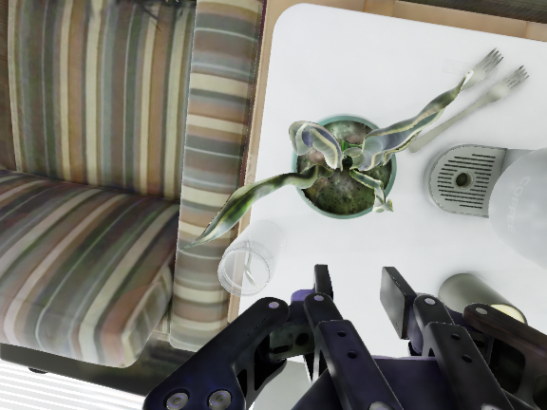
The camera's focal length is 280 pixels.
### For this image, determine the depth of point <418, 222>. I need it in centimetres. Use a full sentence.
The z-distance from the camera to point <418, 222> is 44.9 centimetres.

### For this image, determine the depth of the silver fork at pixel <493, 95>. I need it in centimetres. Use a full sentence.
The z-distance from the camera to the silver fork at pixel <493, 95> is 37.5 centimetres.

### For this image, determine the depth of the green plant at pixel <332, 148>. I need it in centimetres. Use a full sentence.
The z-distance from the camera to the green plant at pixel <332, 148> is 20.8 centimetres.

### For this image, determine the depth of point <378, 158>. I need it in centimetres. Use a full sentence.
The z-distance from the camera to point <378, 158> is 25.0 centimetres.

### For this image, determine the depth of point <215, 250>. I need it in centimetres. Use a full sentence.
The z-distance from the camera to point <215, 250> is 57.5 centimetres.

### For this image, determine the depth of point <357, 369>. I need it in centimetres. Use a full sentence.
The z-distance from the camera to point <357, 369> is 7.2 centimetres.

